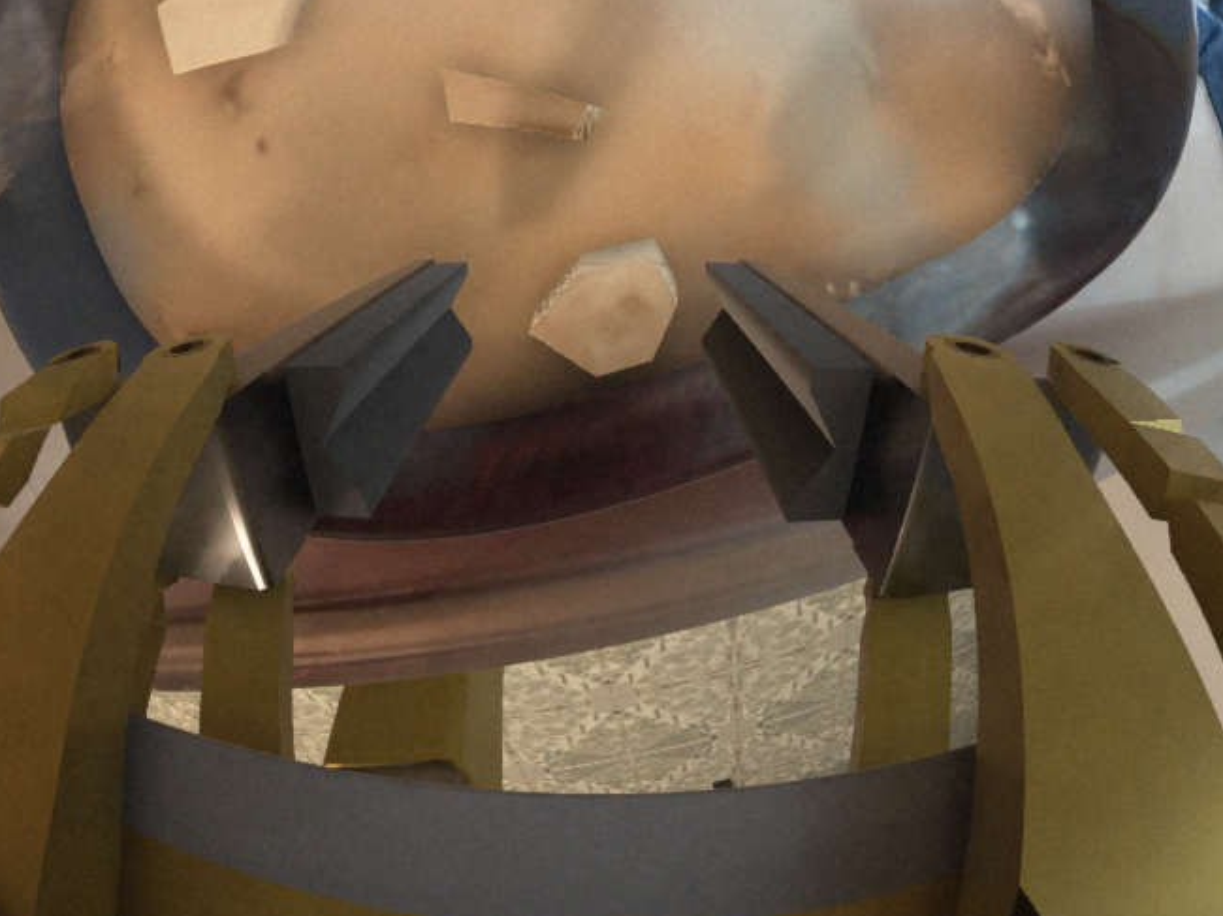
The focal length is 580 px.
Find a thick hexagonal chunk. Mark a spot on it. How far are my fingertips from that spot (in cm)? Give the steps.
Where the fingertips would meet: pixel (586, 301), depth ≈ 12.8 cm
Thick hexagonal chunk: pixel (599, 305), depth ≈ 14.3 cm
Forward = object depth - fingertip depth = 14.3 - 12.8 = 1.5 cm
Right of the fingertips ≈ 0.3 cm
Down from the fingertips ≈ -0.2 cm
Total distance = √(forward² + right² + down²) = √(1.5² + 0.3² + (-0.2)²) = 1.5 cm
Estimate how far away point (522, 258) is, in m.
0.150
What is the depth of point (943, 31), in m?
0.132
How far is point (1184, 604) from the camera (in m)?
0.738
